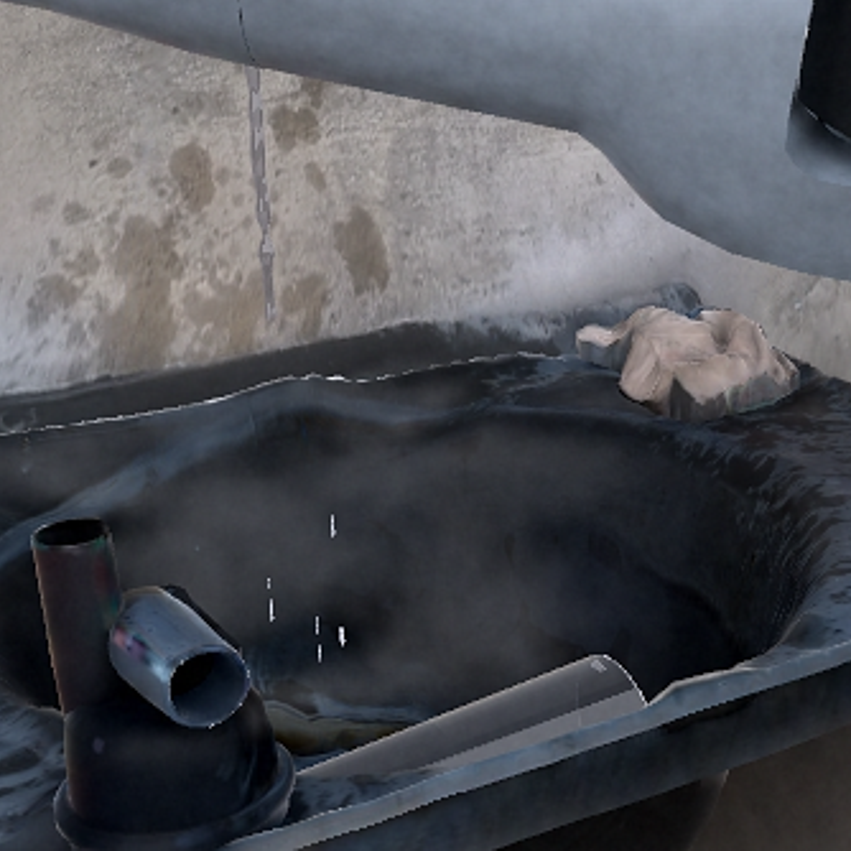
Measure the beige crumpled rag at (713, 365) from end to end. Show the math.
True size ≈ 15.0 cm
Edge pixels: (583, 361), (797, 368)
Size in pixels = √((797 - 583)² + (368 - 361)²) = 214 px
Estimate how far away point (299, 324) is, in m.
1.23
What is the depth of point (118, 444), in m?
1.16
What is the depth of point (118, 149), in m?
1.14
